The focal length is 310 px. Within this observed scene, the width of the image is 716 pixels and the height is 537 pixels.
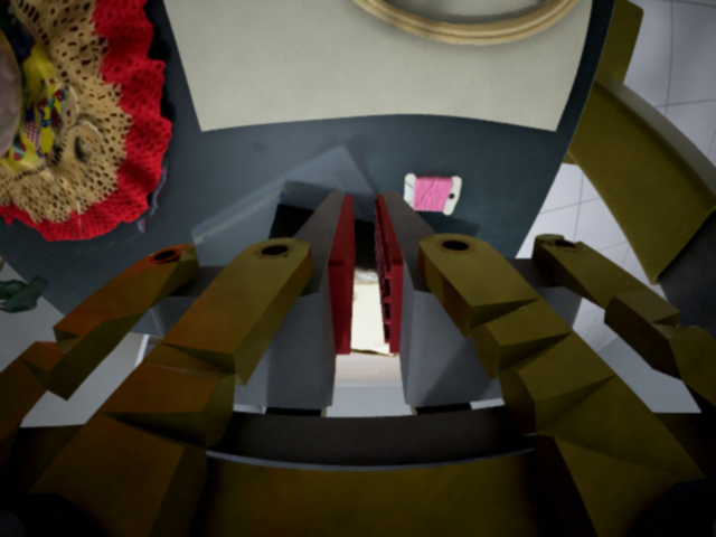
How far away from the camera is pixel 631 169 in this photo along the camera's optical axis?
273 millimetres

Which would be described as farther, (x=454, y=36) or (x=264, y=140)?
(x=264, y=140)

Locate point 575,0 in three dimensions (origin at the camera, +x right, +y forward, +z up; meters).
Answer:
(0.115, 0.091, 0.141)

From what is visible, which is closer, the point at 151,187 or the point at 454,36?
the point at 454,36

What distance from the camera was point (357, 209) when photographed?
0.24m

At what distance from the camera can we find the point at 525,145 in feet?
0.61

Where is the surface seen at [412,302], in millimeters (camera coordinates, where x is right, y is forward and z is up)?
(8, 44, -5)

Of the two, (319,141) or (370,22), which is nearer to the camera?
(370,22)

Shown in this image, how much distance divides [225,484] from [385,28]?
182mm

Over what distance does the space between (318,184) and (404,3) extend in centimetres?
13.7

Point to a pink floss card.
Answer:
(429, 190)

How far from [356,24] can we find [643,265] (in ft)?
1.30

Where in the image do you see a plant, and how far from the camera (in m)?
[18,299], 0.151 m

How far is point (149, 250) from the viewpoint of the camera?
279mm

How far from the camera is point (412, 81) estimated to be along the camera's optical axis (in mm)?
155

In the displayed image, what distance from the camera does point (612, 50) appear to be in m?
0.43

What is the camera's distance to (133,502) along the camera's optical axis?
0.036ft

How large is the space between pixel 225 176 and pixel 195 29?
0.11 metres

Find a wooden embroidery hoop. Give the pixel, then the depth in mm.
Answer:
(507, 28), 115 mm

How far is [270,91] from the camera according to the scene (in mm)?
159
